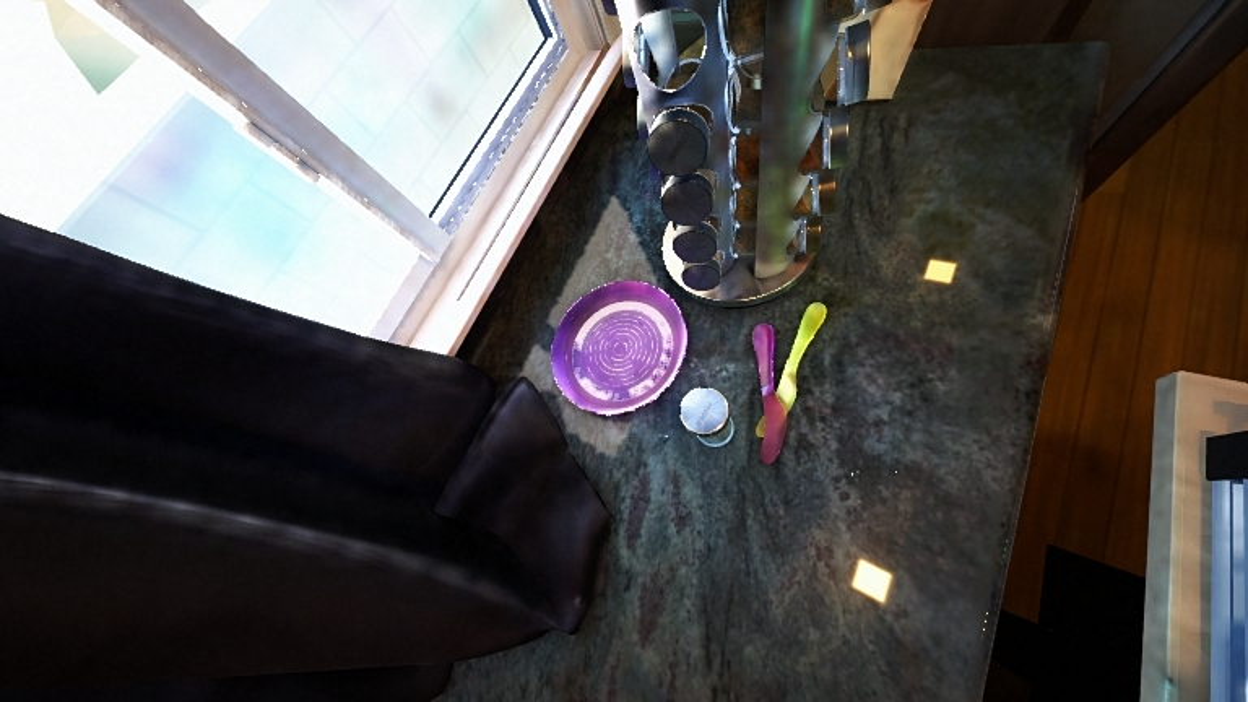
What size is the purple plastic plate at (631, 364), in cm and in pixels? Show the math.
True size: about 18.5 cm
Edge pixels: (568, 398), (669, 297)
Apparent size = sqrt((669 - 568)^2 + (398 - 297)^2) = 143 px
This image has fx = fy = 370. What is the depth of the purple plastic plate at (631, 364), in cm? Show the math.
Depth = focal length * true size / apparent size = 370 * 18.5 / 143 = 47.9 cm
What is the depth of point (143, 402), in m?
0.273
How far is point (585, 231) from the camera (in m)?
0.605
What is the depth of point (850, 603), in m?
0.333
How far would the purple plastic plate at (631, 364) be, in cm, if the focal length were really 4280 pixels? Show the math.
Depth = focal length * true size / apparent size = 4280 * 18.5 / 143 = 553.7 cm
